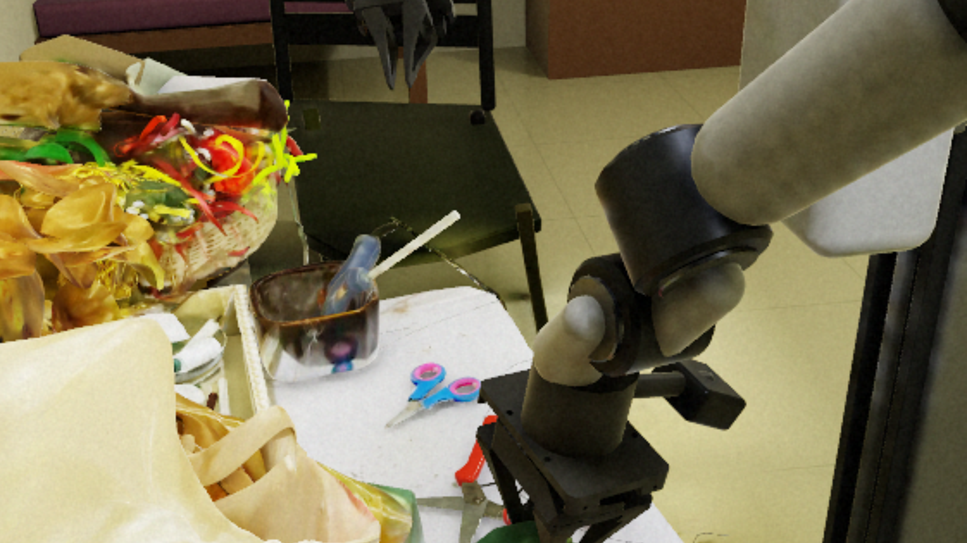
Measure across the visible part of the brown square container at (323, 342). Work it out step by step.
Real span ≈ 12.2 cm
Edges: (255, 332), (378, 307)
Span in the image = √((378 - 255)² + (332 - 307)²) = 126 px
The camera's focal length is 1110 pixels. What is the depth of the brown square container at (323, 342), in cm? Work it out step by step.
Distance = focal length · real span / span in the image = 1110 · 12.2 / 126 = 107.5 cm
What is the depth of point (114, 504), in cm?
46.0
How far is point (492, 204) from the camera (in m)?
2.293
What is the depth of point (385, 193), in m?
2.392
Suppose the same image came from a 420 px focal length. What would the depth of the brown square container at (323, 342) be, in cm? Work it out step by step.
Distance = focal length · real span / span in the image = 420 · 12.2 / 126 = 40.7 cm
